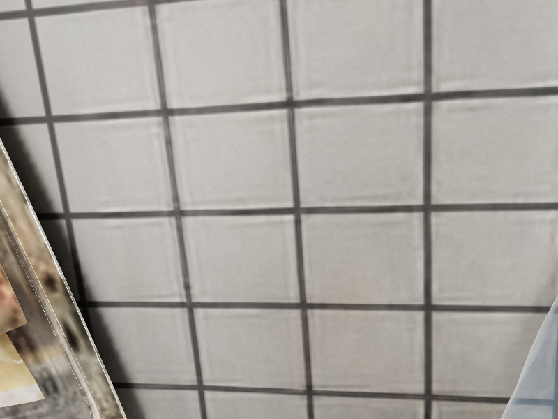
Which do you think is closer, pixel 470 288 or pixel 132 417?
pixel 470 288

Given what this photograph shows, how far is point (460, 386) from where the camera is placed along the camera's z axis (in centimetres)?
21.5

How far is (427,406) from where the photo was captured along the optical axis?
22.0 cm

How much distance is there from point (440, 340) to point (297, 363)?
0.057 metres

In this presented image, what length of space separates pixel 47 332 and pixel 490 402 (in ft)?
0.603

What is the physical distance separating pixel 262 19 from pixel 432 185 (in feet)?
0.267

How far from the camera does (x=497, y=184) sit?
194mm

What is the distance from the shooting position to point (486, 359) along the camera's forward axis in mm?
210

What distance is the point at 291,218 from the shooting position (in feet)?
0.703

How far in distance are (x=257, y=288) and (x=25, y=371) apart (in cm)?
10.3

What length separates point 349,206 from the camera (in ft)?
0.683

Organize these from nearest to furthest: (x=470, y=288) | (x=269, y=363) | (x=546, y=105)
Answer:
(x=546, y=105) → (x=470, y=288) → (x=269, y=363)

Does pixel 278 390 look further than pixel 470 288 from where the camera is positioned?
Yes

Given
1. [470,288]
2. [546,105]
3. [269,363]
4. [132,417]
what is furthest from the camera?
[132,417]

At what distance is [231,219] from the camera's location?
8.65 inches

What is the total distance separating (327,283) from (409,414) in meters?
0.063

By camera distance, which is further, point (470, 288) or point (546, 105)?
point (470, 288)

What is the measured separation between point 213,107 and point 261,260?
0.060m

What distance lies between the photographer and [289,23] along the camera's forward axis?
19.7 centimetres

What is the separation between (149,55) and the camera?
0.693ft

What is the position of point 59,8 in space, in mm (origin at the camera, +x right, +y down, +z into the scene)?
(-79, -72, 214)

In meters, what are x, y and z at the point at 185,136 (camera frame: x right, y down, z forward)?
(-0.034, -0.027, 0.216)

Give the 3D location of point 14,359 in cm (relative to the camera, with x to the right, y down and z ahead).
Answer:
(-10.7, 6.1, 23.5)
